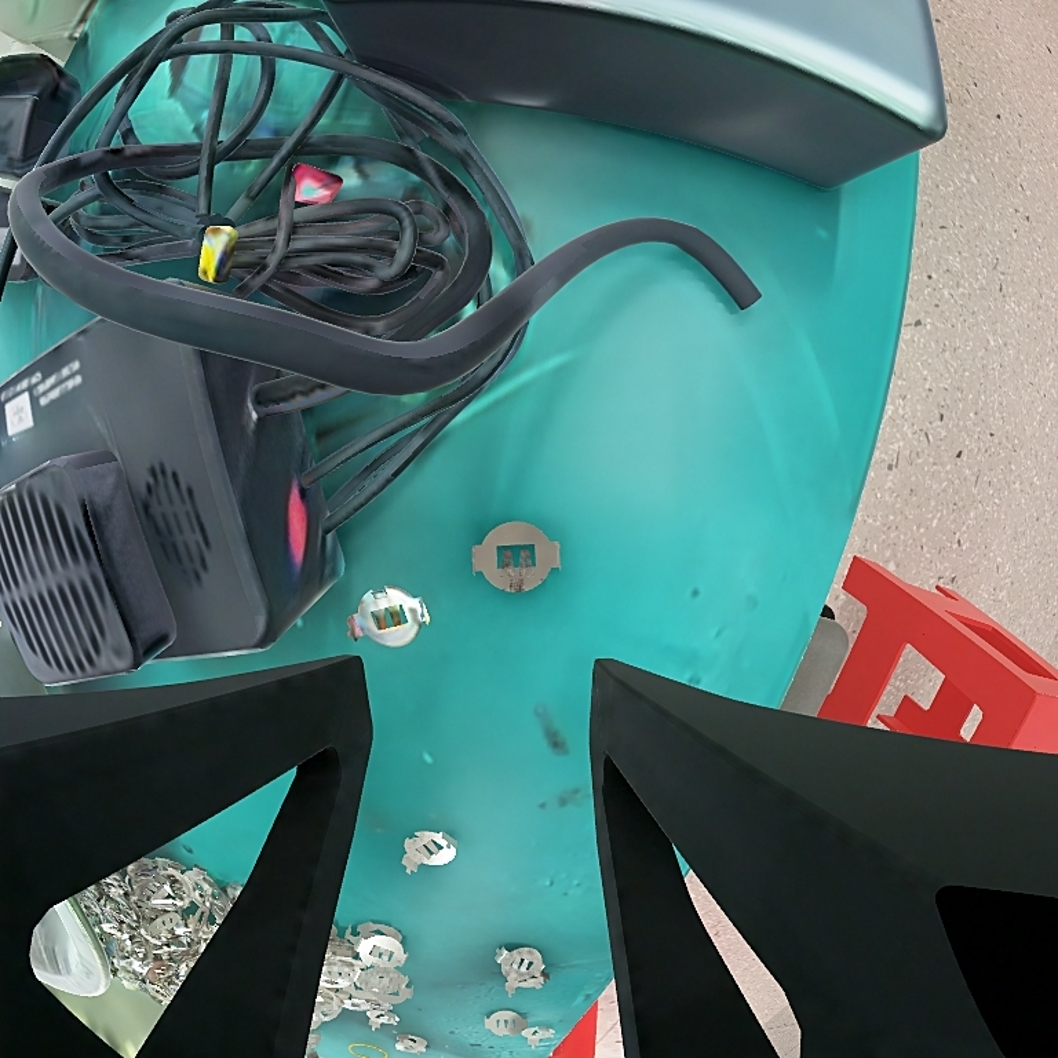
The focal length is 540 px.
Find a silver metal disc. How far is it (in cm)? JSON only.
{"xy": [413, 608], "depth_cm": 13.8}
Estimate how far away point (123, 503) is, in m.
0.082
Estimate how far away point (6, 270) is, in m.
0.069
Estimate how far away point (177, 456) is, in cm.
8.3
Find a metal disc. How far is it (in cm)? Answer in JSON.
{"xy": [451, 843], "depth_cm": 15.5}
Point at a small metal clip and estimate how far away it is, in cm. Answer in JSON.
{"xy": [526, 575], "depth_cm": 12.7}
